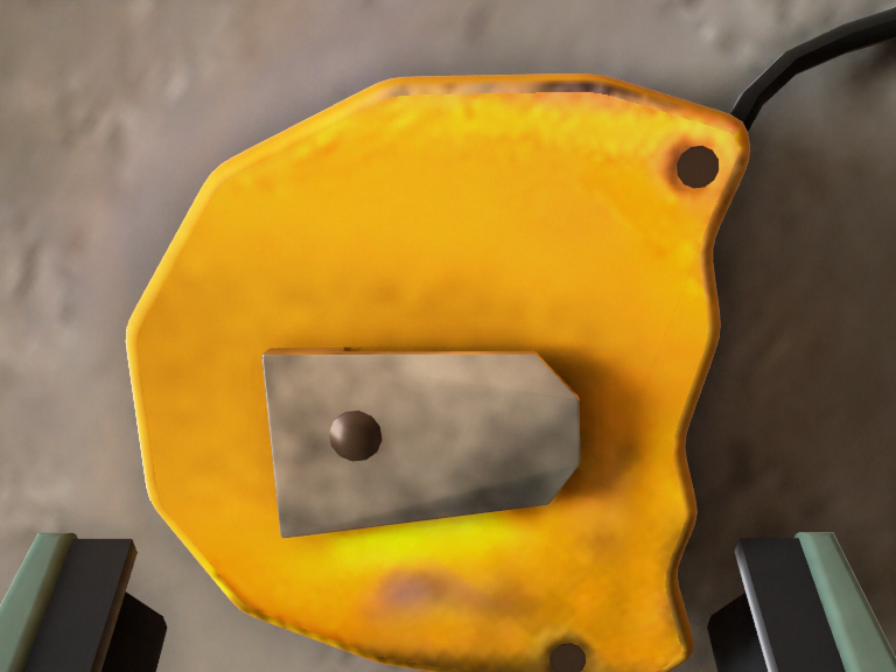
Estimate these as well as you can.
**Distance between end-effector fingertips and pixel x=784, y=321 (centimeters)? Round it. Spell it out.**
six centimetres

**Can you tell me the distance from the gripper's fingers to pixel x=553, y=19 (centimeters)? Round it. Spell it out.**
seven centimetres

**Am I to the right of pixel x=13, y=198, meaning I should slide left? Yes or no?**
yes

